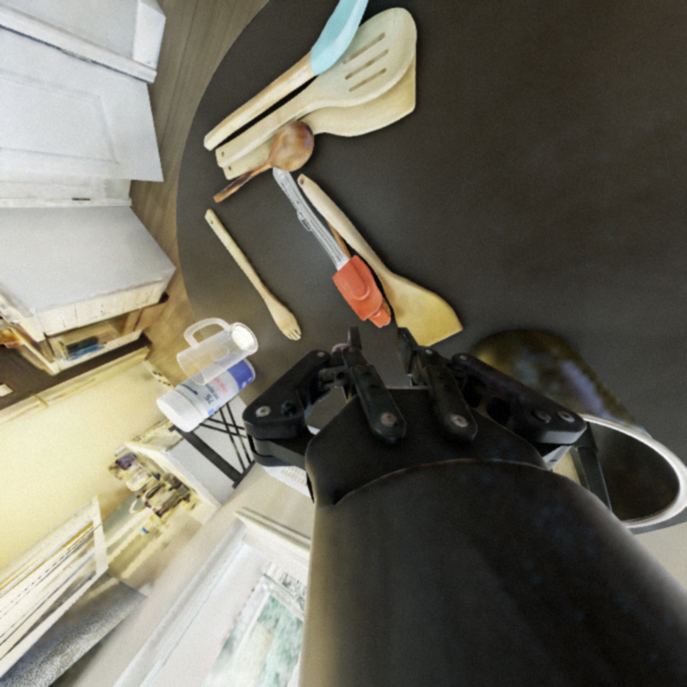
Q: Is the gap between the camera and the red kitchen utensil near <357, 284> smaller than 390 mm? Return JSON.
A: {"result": true}
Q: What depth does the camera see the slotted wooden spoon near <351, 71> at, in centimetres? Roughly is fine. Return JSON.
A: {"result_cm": 22}
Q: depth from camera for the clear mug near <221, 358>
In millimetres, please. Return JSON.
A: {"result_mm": 475}
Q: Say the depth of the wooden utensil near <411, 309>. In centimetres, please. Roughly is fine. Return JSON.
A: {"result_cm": 32}
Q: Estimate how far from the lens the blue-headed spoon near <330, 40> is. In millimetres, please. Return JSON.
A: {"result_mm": 207}
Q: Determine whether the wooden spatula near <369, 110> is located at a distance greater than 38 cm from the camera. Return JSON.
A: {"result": false}
